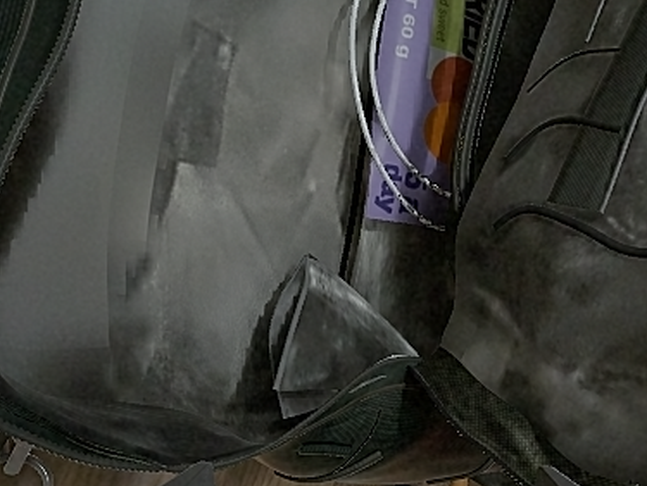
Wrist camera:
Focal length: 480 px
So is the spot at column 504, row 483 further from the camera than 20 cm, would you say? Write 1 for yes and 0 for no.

1

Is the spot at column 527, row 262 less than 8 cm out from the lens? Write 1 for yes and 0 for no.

0

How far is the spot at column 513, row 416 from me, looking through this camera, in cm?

17.8 cm.

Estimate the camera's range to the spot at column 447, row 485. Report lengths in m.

0.394 m.

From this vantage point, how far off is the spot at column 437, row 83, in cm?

26.0 cm.

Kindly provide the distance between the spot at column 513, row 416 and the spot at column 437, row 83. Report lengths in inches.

6.8 in.

